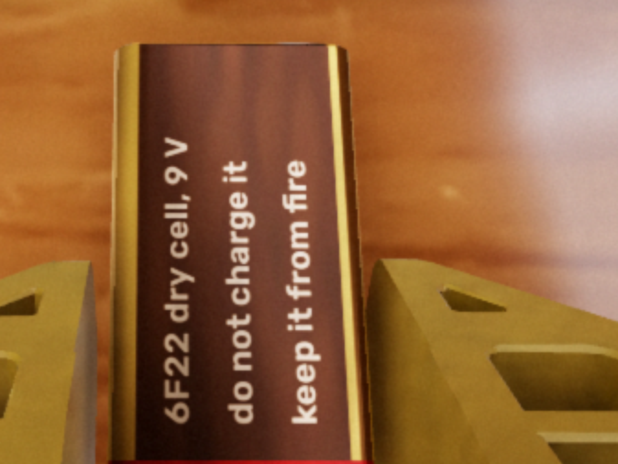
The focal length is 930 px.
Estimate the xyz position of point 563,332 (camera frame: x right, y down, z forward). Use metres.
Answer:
(0.020, 0.008, 0.079)

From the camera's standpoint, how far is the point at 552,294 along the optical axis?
12.8 cm

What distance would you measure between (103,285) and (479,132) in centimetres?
5.4

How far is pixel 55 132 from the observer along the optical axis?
12.5cm

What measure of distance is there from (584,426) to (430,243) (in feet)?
0.207

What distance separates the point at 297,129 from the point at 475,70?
4.4 cm

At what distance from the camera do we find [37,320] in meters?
0.075

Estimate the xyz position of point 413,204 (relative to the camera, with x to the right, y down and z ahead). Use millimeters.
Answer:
(14, -4, 127)

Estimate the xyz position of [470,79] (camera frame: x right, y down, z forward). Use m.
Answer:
(0.021, -0.020, 0.128)

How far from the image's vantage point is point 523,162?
12.8 cm

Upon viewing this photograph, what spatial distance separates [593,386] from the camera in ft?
0.259

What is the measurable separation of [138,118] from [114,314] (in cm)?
2.0

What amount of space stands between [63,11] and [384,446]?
0.242 ft

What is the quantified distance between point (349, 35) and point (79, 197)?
1.68 inches

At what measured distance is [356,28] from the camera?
0.128 meters

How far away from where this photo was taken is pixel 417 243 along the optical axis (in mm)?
127

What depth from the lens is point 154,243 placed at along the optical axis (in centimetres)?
8.8

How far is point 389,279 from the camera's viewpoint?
8.9 centimetres
